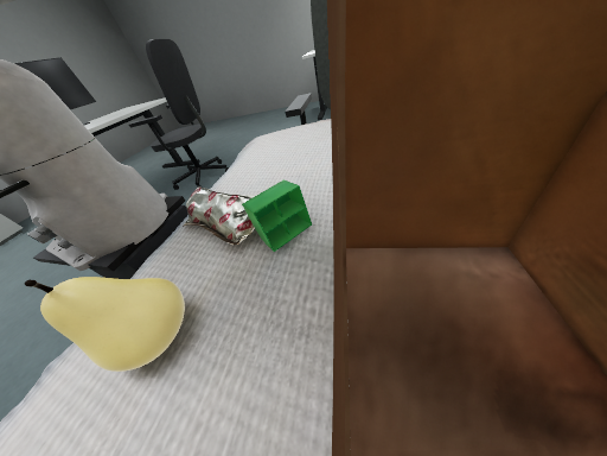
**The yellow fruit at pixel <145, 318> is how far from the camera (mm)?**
159 mm

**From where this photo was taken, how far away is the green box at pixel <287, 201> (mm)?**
277 mm

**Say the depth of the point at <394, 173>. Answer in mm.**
161 mm

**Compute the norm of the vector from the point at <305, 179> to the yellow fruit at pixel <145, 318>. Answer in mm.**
291 mm

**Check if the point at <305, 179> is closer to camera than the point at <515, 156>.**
no

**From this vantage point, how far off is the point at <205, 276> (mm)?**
249 mm

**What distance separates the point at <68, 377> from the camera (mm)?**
193 mm

